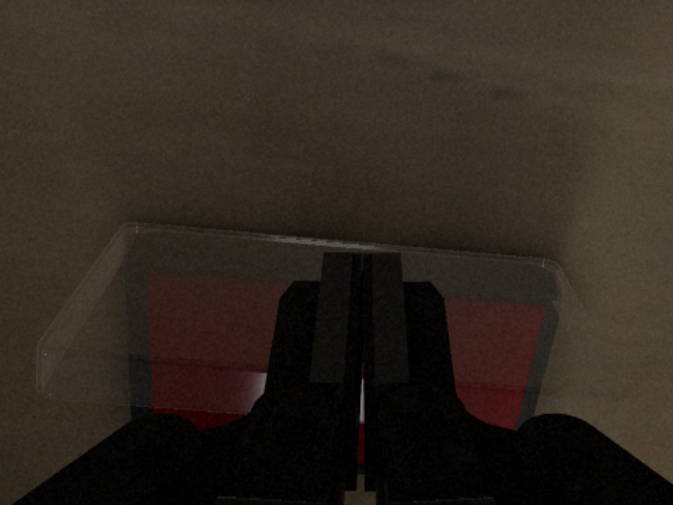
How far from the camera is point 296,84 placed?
25.6 centimetres

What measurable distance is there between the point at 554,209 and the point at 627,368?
65 millimetres

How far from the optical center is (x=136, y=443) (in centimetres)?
12.8

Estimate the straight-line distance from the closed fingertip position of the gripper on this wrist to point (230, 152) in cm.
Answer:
10.9

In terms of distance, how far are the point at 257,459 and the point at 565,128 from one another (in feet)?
0.533

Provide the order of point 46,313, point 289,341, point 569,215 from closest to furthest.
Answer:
1. point 289,341
2. point 569,215
3. point 46,313

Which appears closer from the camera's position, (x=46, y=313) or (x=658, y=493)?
(x=658, y=493)

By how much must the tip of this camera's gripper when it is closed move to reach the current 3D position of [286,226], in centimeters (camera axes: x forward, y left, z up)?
(10.9, 1.9, 1.9)

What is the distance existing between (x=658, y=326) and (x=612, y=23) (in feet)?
0.327

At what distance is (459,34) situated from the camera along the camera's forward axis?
247mm

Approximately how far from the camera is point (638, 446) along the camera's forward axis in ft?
1.063

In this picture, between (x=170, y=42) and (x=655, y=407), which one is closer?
(x=170, y=42)

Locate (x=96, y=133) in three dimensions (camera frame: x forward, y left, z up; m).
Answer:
(0.267, 0.064, 0.032)

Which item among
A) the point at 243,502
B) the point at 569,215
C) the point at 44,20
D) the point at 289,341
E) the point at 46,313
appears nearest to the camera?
the point at 243,502

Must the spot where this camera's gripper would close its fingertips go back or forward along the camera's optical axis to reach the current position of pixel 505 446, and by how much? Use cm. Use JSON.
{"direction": "back", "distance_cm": 3.7}

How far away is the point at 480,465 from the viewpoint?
13.2cm

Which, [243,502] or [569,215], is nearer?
[243,502]

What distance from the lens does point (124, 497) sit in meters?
0.123

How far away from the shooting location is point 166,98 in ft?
0.854

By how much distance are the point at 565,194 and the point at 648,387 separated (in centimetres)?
7.9

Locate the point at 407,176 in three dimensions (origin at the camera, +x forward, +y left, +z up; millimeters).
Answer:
(270, -20, 21)

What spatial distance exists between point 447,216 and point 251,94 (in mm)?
65

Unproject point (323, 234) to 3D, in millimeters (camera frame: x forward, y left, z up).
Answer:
(282, 4, 5)

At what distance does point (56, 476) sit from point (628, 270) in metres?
0.201

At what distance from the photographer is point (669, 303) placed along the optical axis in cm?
29.1

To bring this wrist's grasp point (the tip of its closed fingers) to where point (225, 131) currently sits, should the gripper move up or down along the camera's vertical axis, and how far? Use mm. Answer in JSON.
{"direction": "up", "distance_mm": 44}

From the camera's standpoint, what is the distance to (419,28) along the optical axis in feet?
0.809
